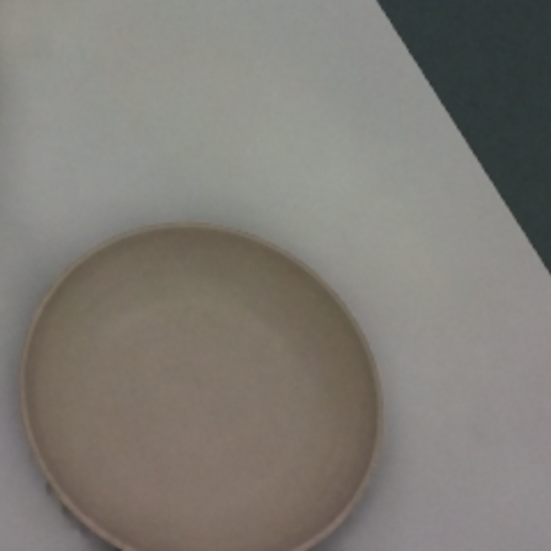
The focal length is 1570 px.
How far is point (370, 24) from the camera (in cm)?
113.9
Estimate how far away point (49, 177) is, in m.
1.027
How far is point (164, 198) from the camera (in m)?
1.033
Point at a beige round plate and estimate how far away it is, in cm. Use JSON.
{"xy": [214, 400], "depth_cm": 95.7}
